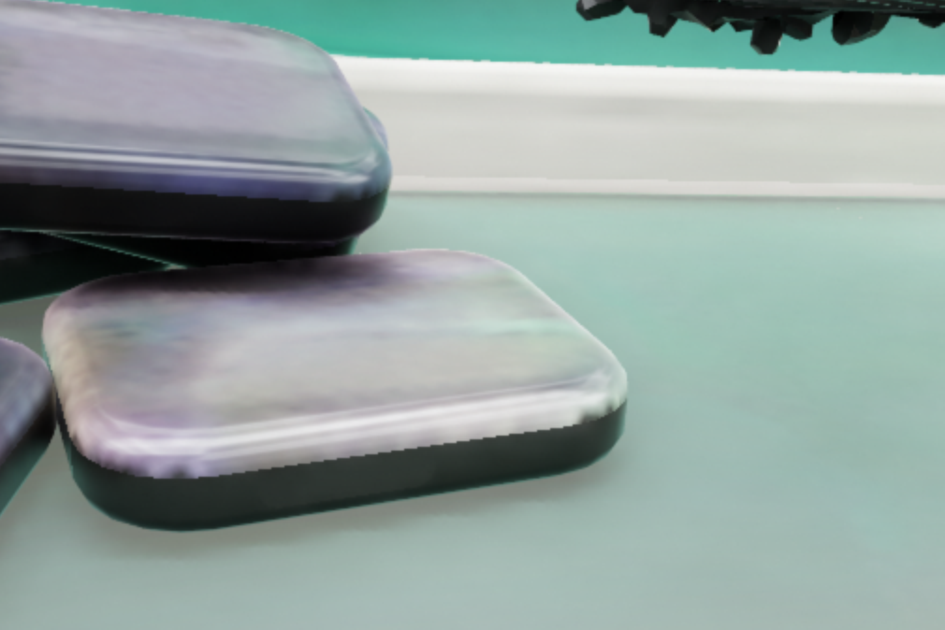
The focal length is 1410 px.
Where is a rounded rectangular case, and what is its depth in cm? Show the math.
Position in the image: (378, 369)
Edge pixels: (56, 411), (619, 364)
Size in pixels = √((619 − 56)² + (411 − 364)²) = 565 px
Physical size ≈ 4.5 cm
Depth = focal length × physical size ÷ size in pixels = 1410 × 4.5 ÷ 565 = 11.2 cm
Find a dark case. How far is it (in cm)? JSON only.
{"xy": [261, 126], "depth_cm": 13.3}
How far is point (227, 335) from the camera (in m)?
0.12
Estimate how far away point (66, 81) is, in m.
0.13
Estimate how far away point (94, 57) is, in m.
0.14
